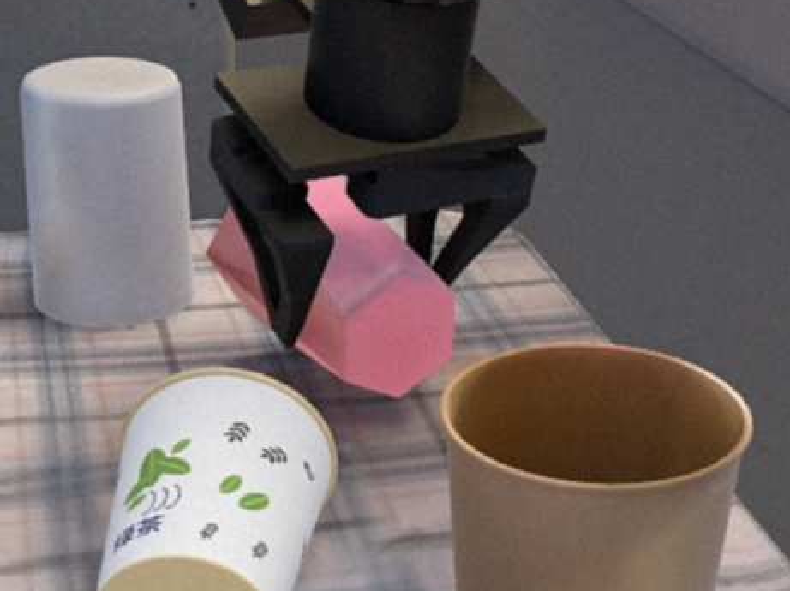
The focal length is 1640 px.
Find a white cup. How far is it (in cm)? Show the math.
Position in the image: (95, 148)
Opposite edges: (98, 56), (116, 326)
Apparent span = √((116 - 98)² + (326 - 56)²) = 271 px
Real span ≈ 12.0 cm
Depth = focal length · real span / apparent span = 1640 · 12.0 / 271 = 72.6 cm
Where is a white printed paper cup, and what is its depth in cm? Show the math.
Position in the image: (184, 552)
Opposite edges: (111, 515), (308, 545)
Apparent span = √((308 - 111)² + (545 - 515)²) = 199 px
Real span ≈ 6.0 cm
Depth = focal length · real span / apparent span = 1640 · 6.0 / 199 = 49.4 cm
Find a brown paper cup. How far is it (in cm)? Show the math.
Position in the image: (605, 559)
Opposite edges: (452, 543), (724, 543)
Apparent span = 724 - 452 = 272 px
Real span ≈ 7.8 cm
Depth = focal length · real span / apparent span = 1640 · 7.8 / 272 = 47.0 cm
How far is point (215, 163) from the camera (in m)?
0.60
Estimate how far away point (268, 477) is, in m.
0.50
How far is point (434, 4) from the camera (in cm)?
53.6
